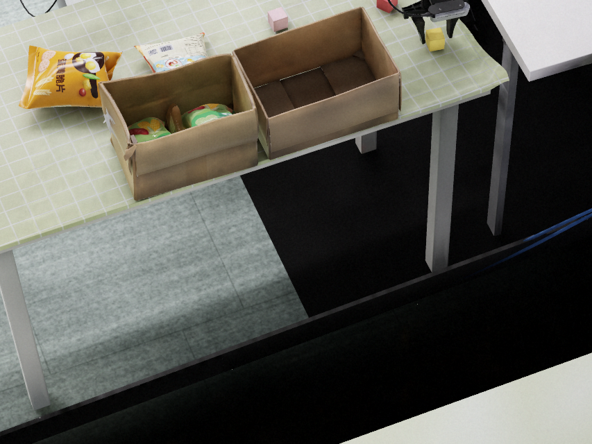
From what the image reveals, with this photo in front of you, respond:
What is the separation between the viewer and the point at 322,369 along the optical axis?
448.3 cm

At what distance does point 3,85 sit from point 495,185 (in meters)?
1.25

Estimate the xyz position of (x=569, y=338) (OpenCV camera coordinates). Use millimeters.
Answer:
(666, 285, 4517)

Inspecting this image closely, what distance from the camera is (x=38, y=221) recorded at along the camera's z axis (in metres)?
3.87

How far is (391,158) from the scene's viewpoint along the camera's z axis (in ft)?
15.97

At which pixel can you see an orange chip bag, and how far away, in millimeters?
(52,89), 3992 millimeters

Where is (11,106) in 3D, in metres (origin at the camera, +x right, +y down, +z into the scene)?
(-0.621, -0.252, 4.059)

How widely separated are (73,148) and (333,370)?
35.98 inches

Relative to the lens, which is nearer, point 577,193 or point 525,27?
point 525,27

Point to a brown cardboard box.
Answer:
(287,116)

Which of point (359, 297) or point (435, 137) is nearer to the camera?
point (435, 137)

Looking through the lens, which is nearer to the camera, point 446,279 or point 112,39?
point 112,39

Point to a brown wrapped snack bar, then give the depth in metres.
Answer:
[170,116], 3.943 metres

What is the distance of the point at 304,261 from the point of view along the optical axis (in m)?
4.68

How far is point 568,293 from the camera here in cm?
459.8

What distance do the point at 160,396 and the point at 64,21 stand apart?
0.93 meters

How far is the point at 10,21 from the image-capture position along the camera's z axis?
5200 mm

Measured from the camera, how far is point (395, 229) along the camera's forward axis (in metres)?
4.73

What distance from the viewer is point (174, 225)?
475.6 cm

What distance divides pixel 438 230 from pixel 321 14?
2.123 feet
